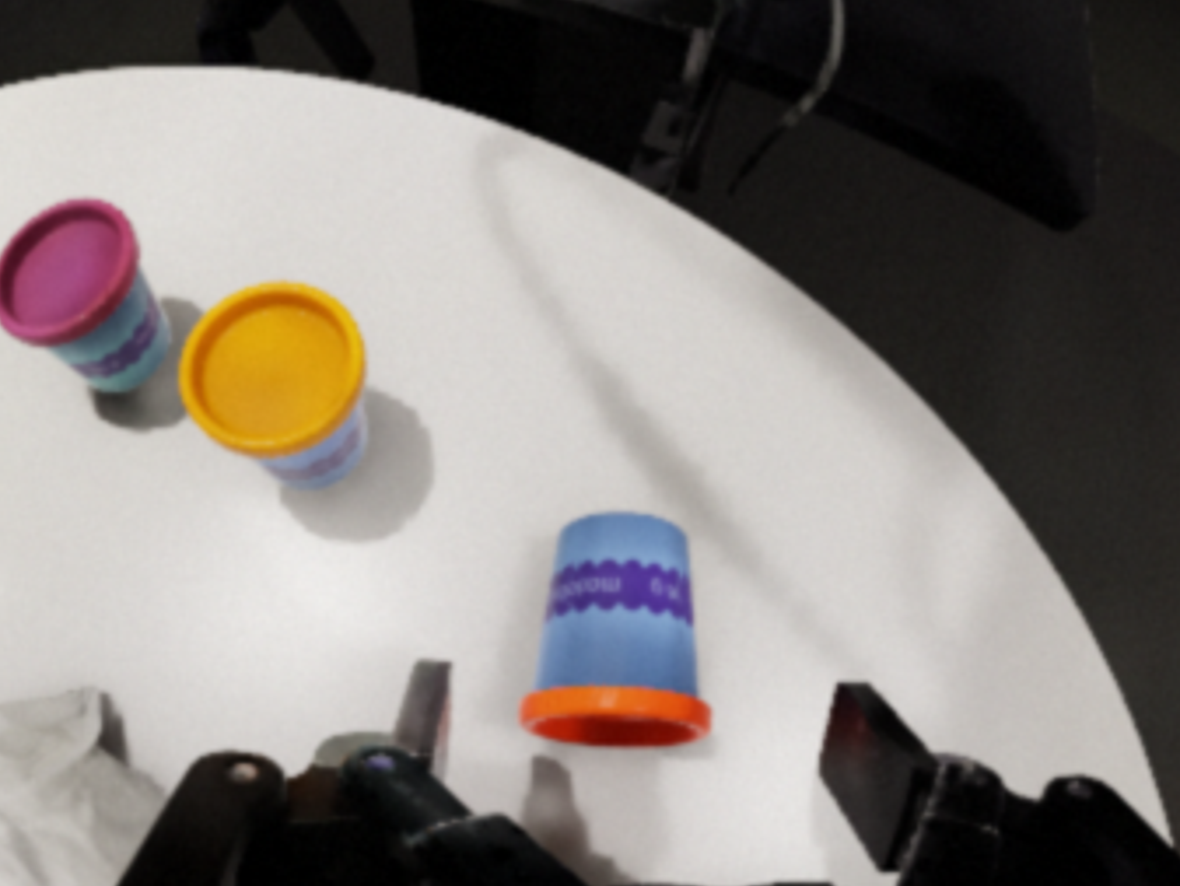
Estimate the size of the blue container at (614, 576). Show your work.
Real size ≈ 3.9 cm
Edge pixels: (546, 601), (692, 604)
Size in the image = √((692 − 546)² + (604 − 601)²) = 146 px
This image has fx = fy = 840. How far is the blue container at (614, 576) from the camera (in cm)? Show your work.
Distance = focal length × real size / size in the image = 840 × 3.9 / 146 = 22.4 cm
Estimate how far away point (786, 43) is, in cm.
29.0
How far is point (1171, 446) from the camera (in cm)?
106.3
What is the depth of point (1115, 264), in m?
1.156
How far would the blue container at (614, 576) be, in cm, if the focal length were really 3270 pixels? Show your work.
Distance = focal length × real size / size in the image = 3270 × 3.9 / 146 = 87.3 cm
